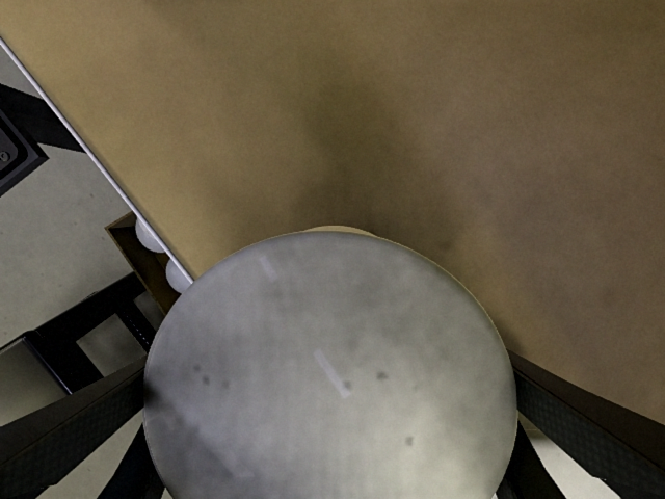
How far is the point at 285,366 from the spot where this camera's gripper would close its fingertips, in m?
0.036

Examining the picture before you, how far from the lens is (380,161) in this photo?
17.3 cm

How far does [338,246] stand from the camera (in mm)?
64

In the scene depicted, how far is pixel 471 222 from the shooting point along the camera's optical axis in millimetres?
179

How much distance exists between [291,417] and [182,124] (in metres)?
0.171

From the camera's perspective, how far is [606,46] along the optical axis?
164mm

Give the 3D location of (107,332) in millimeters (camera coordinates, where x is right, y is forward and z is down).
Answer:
(-540, 702, 198)

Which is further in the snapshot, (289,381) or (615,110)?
(615,110)

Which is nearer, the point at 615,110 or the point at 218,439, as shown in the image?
the point at 218,439

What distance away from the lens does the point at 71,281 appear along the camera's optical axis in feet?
2.239

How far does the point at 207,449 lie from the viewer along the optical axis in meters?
0.067

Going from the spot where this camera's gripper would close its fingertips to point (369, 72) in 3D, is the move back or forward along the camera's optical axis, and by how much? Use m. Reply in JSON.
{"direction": "forward", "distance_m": 0.069}

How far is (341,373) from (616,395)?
0.797 ft

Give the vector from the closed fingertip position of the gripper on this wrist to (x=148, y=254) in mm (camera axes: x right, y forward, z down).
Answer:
(-409, 554, -23)

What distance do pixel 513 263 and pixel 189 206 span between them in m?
0.202

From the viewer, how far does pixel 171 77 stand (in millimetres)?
165

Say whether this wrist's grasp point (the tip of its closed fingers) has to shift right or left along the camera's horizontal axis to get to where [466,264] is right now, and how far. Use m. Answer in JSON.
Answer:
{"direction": "right", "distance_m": 0.085}

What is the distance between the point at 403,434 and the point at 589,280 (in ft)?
0.628

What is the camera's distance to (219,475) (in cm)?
6.8

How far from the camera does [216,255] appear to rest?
180 mm

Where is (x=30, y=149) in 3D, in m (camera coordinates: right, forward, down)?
(-0.314, 0.304, -0.104)

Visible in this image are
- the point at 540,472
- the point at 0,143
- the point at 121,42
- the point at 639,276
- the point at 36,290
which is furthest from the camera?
the point at 36,290

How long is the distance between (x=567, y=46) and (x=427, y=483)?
0.223m

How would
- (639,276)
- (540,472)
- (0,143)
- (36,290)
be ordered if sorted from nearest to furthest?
(540,472) → (639,276) → (0,143) → (36,290)

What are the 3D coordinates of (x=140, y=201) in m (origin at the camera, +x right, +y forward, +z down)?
(-0.115, 0.175, -0.029)

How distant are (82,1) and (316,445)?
24.2 centimetres

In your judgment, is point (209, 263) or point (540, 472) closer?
point (540, 472)
